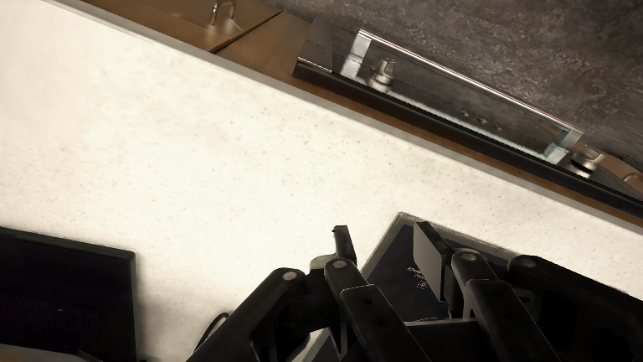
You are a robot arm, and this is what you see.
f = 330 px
[request] Need depth of the oven knob located at 378,74 from the camera. Round it.
[reply] 44 cm
[request] Are the camera and the spot at pixel 95,347 separated by more than 72 cm? Return a boolean.
[reply] false
[request] Work out which of the spot at pixel 353,201 and the spot at pixel 566,313 is closer to the camera.
[reply] the spot at pixel 566,313
[request] Which is farther from the spot the photo was taken from, the spot at pixel 571,276 or the spot at pixel 90,137?
[reply] the spot at pixel 90,137
[request] Find the distance between the spot at pixel 231,154 and the camera. Round it.
[reply] 30 cm
[request] Distance from the oven knob located at 378,74 to the spot at pixel 95,347? Round it.
[reply] 52 cm
